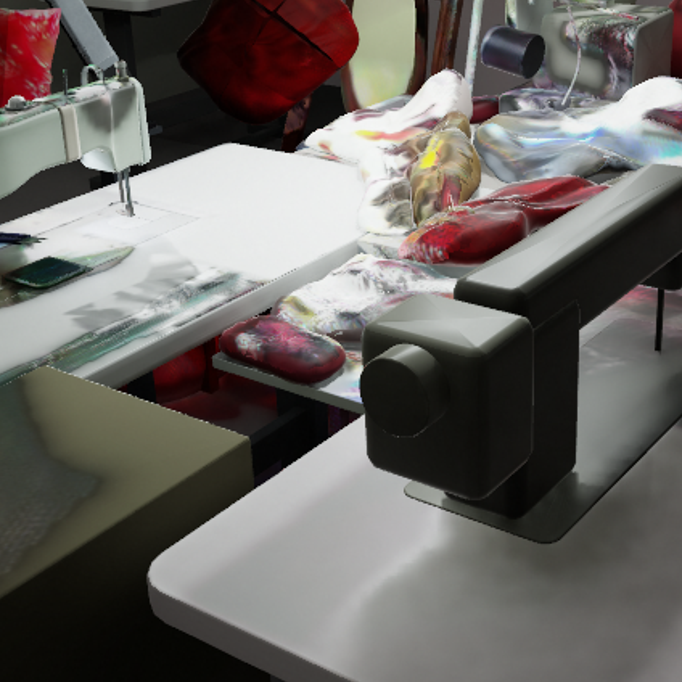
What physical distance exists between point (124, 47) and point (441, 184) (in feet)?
8.432

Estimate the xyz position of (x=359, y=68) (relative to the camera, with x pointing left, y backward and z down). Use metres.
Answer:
(-0.045, -3.033, -0.668)

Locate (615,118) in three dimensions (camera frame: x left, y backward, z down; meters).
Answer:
(-0.510, -2.291, -0.413)

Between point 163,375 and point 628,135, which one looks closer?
point 628,135

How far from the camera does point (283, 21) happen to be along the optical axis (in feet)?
8.519

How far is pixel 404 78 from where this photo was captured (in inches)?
116.49

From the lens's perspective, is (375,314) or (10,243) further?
(10,243)

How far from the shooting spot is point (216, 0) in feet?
8.726

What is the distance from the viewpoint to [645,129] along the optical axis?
2229mm

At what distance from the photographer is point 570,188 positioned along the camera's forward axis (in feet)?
6.571

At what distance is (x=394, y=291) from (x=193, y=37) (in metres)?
1.177

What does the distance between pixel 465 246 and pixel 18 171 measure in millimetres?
652

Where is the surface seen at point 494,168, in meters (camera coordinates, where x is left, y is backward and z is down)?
(-0.272, -2.191, -0.305)

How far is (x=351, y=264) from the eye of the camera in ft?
6.150

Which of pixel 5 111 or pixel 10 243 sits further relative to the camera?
pixel 10 243

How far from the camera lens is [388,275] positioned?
5.984 ft

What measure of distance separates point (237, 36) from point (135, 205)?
0.657 meters

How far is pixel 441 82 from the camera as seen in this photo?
2398mm

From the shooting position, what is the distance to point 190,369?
120.70 inches

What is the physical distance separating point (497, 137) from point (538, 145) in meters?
0.076

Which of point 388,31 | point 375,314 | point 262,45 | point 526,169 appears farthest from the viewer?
point 388,31

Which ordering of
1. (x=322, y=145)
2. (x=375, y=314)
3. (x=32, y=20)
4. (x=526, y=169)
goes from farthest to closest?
(x=322, y=145) > (x=526, y=169) > (x=32, y=20) > (x=375, y=314)

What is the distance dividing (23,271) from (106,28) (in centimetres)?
267.9
